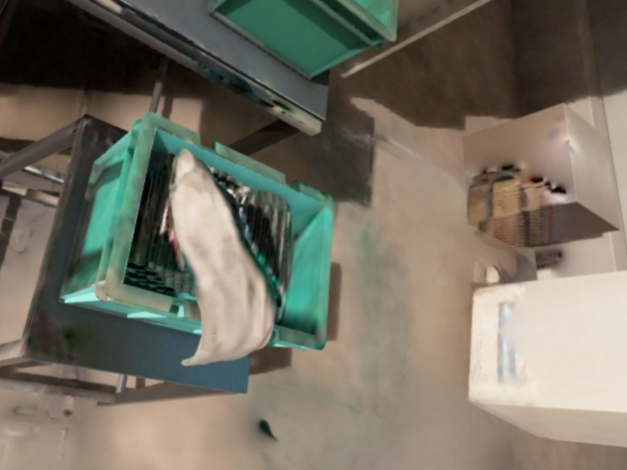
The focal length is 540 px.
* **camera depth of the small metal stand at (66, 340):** 60 cm
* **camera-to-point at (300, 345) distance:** 65 cm
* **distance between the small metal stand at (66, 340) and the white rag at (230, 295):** 21 cm
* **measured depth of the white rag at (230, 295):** 57 cm
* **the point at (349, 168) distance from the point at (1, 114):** 115 cm
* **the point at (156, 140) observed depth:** 58 cm
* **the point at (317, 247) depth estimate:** 71 cm
